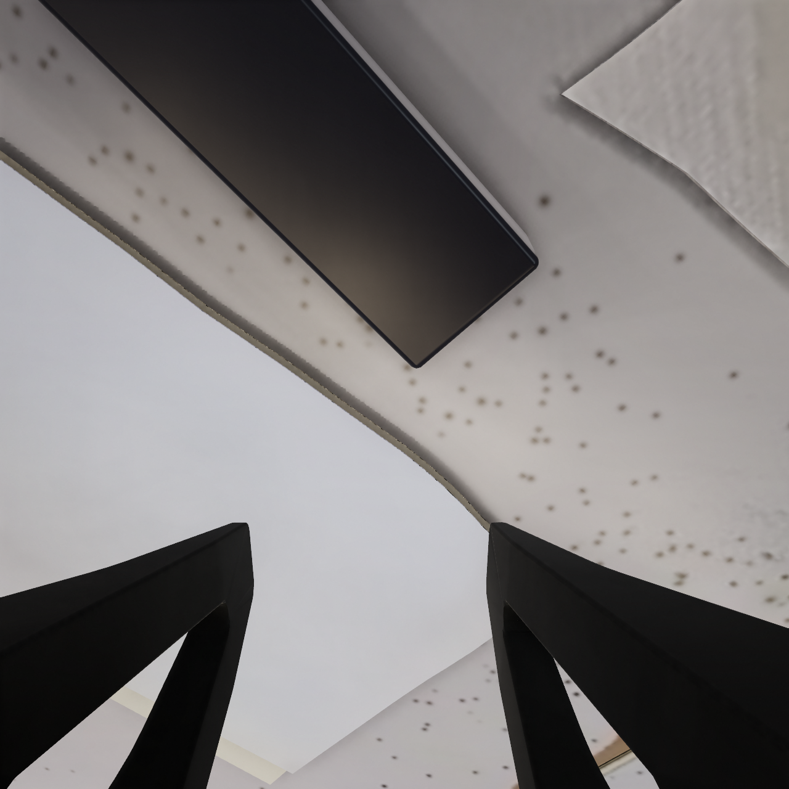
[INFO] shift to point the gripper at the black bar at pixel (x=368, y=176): 0 cm to the left / 6 cm up
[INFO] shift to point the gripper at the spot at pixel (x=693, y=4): 6 cm to the right / 10 cm up
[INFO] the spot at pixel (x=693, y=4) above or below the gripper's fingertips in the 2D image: above
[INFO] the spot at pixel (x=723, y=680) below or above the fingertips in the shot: below
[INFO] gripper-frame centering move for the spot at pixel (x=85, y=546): 10 cm to the left / 5 cm down
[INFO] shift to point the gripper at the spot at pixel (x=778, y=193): 9 cm to the right / 6 cm up
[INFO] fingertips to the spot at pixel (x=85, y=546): 13 cm
